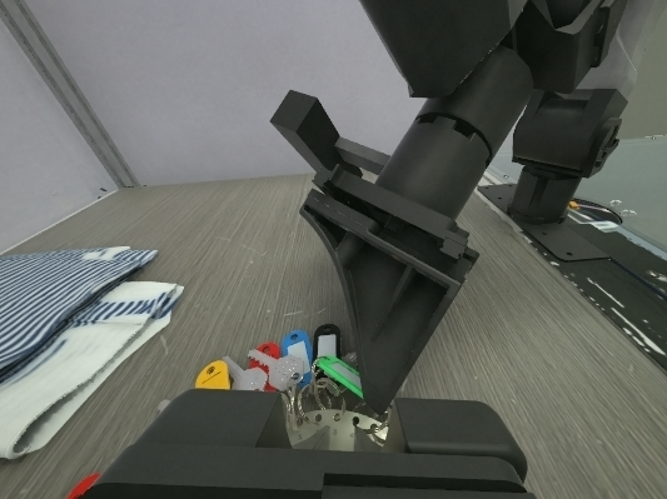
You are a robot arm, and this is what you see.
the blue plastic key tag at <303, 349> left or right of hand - Left
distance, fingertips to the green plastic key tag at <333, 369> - 3.3 centimetres
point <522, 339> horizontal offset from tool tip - 14.0 centimetres to the right
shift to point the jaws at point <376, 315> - 1.9 centimetres to the right, then 6.5 centimetres up
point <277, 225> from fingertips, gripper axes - 11.1 centimetres to the left, then 8.3 centimetres up, then 24.8 centimetres forward
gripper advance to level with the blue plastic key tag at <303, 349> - 6.0 centimetres
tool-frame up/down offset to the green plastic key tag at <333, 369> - 2.8 centimetres up
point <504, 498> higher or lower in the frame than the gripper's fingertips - Lower
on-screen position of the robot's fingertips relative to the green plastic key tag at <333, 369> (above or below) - Below
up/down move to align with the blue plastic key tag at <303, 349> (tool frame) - 1.0 centimetres up
